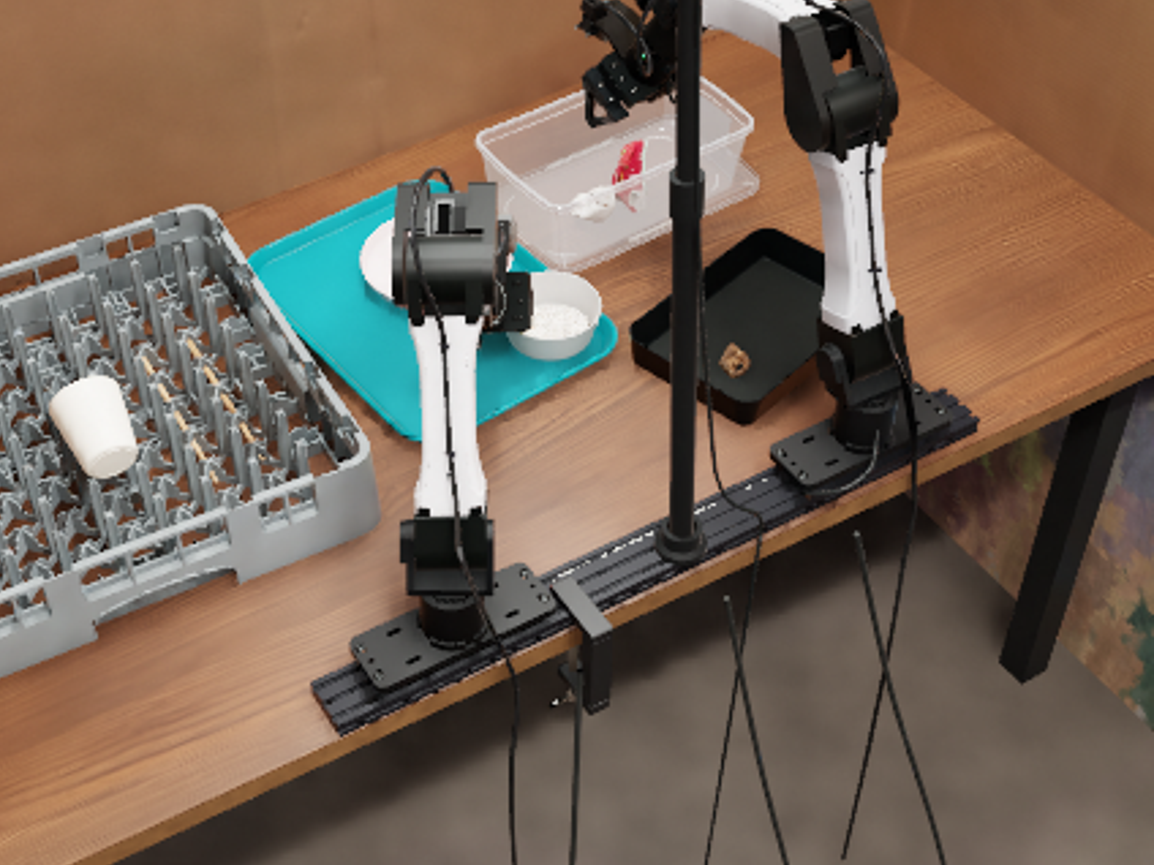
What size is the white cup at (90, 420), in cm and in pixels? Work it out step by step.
Actual size ~ 10.2 cm
Endpoints: (77, 381), (109, 475)
Size in the image = sqrt((109 - 77)**2 + (475 - 381)**2) = 99 px
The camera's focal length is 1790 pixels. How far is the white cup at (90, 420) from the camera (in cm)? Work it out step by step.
Distance from the camera = focal length * actual size / size in the image = 1790 * 10.2 / 99 = 184.4 cm
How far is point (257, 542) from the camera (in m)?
1.83
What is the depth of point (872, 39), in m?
1.65
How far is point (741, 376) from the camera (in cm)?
204.5
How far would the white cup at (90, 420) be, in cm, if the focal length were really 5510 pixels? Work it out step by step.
Distance from the camera = focal length * actual size / size in the image = 5510 * 10.2 / 99 = 567.7 cm
